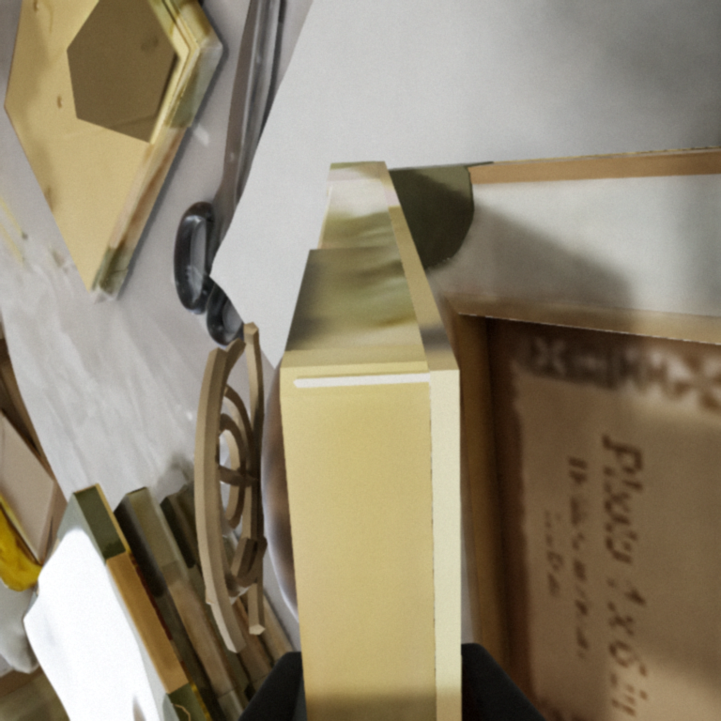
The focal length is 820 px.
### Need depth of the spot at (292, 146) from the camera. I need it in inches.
I'd estimate 13.9 in.

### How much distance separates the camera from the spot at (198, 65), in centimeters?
About 39.9 cm.

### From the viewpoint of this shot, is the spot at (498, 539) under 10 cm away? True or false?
false

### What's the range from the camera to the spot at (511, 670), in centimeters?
Roughly 28.5 cm from the viewpoint.

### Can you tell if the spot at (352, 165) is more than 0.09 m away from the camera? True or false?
true

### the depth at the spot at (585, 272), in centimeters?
Estimated at 20.7 cm.

